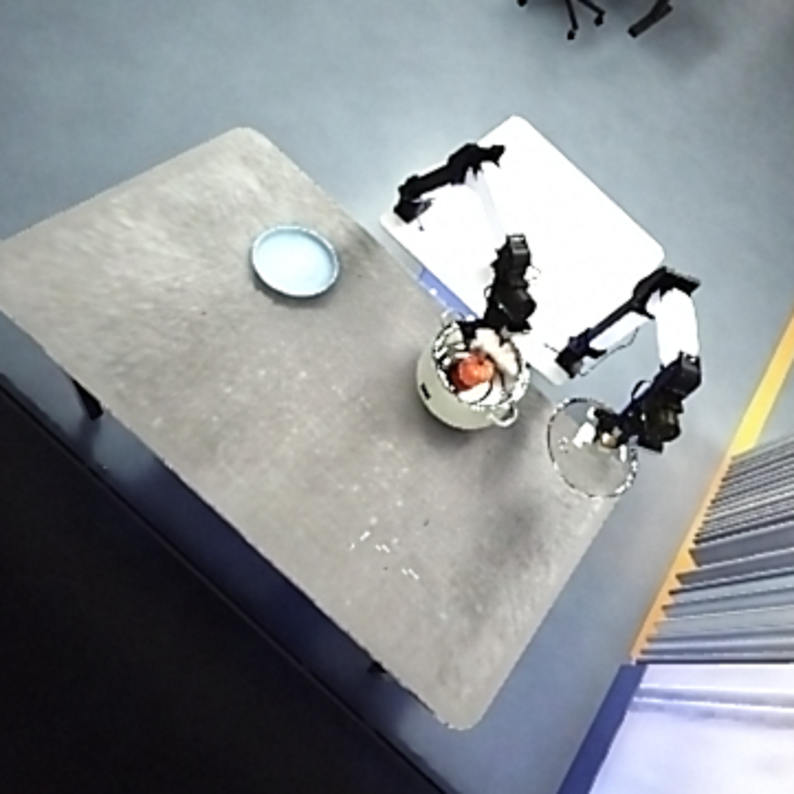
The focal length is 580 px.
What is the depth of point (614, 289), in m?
1.764
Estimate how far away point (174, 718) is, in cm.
159.4
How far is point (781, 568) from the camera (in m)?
1.914
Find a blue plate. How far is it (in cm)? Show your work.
Position in the image: (291, 262)
Edge pixels: (253, 261), (336, 261)
Apparent size = 336 − 253 = 83 px
True size ≈ 19.6 cm
Distance from the camera = focal length × true size ÷ apparent size = 580 × 19.6 ÷ 83 = 137.0 cm
